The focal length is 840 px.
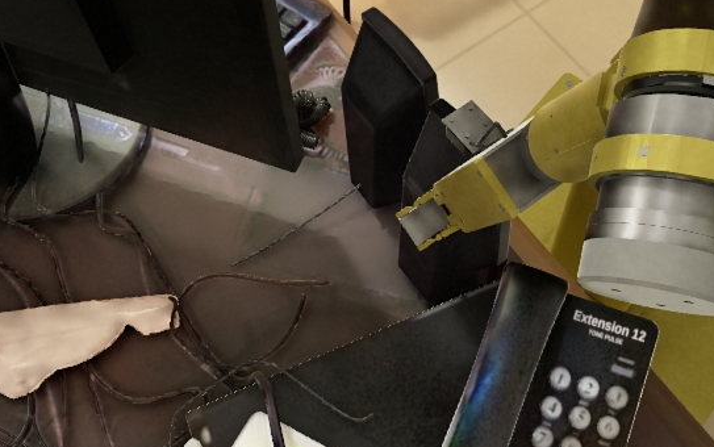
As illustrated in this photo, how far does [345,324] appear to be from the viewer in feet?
2.649

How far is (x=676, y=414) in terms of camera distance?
74.6cm

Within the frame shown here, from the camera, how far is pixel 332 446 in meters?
0.664

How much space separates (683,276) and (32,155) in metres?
0.742

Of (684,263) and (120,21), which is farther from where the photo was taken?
(120,21)

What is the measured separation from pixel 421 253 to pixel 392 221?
114mm

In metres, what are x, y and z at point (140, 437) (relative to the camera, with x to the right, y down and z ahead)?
(-0.200, 0.197, 0.779)

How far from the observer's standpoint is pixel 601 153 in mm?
334

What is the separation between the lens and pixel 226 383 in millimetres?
786

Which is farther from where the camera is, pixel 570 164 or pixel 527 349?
pixel 527 349

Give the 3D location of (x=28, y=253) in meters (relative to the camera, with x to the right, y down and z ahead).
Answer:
(-0.337, 0.030, 0.868)

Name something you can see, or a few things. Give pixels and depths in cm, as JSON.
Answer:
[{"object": "pale pink cloth", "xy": [12, 338], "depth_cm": 80.3}, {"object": "black handset", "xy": [489, 402], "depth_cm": 60.0}, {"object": "dark cable", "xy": [99, 199], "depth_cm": 87.7}]

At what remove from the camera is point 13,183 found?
879 mm

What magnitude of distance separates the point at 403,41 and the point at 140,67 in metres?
0.232

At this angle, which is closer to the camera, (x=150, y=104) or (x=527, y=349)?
(x=527, y=349)

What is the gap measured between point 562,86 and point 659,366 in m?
0.504

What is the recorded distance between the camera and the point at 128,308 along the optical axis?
81.0 cm

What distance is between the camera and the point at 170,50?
691 mm
